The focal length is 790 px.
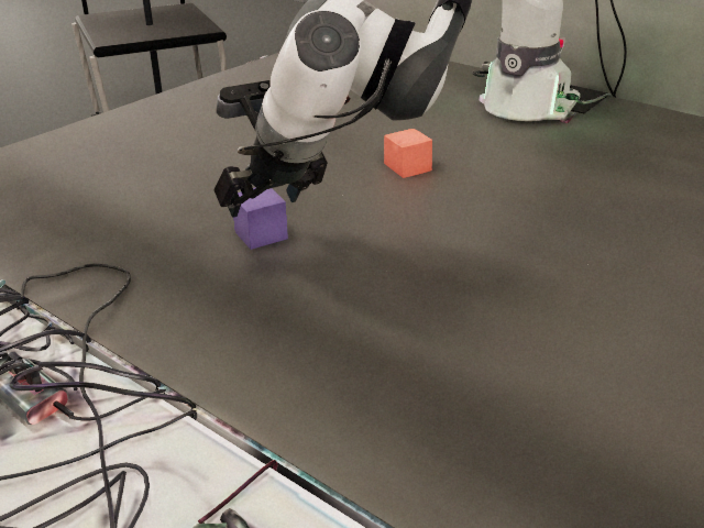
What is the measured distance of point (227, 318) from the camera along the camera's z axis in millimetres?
1000

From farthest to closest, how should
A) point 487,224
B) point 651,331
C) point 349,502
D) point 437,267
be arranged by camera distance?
point 487,224, point 437,267, point 651,331, point 349,502

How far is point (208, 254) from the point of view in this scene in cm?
113.0

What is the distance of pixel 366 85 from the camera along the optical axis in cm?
90.2

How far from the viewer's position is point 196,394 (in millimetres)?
874

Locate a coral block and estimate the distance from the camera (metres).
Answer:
(406, 154), 1.319 metres

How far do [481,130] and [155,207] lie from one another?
637 mm

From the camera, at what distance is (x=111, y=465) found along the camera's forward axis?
0.79 meters

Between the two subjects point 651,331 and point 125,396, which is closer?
point 125,396

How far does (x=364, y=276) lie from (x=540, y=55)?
0.66 m

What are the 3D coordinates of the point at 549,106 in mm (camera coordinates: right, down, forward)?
(383, -306, 1528)

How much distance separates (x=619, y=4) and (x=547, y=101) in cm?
27.3

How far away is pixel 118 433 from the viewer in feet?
2.75

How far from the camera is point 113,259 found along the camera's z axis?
1121 millimetres

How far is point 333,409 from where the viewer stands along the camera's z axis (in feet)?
2.82

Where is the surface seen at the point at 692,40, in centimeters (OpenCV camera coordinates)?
(66.1, -43.5, 153.2)

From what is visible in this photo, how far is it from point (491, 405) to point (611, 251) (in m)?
0.39

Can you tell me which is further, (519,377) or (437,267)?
(437,267)
